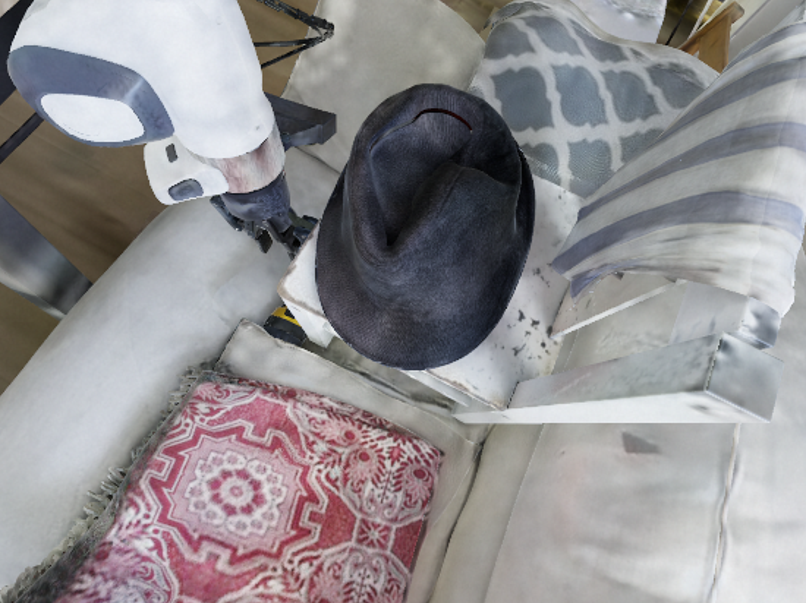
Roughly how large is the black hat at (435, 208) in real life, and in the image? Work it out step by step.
Real size ≈ 24.5 cm
Opposite edges: (375, 361), (480, 98)
Apparent size = √((480 − 375)² + (361 − 98)²) = 283 px
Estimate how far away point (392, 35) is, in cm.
65.9
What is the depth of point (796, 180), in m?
0.20
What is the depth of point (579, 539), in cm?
37.4
